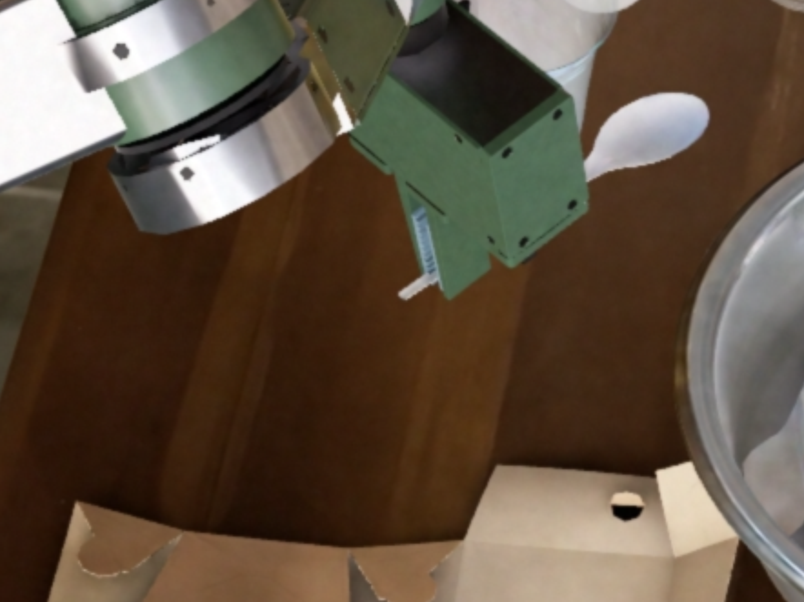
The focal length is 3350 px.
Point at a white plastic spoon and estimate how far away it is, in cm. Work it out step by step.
Position in the image: (670, 113)
Edge pixels: (593, 148), (707, 110)
Size in the image = √((707 − 593)² + (148 − 110)²) = 120 px
True size ≈ 5.3 cm
Distance from the camera = focal length × true size / size in the image = 3350 × 5.3 / 120 = 148.0 cm
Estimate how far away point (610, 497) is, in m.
1.499
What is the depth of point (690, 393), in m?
1.387
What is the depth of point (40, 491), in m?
1.530
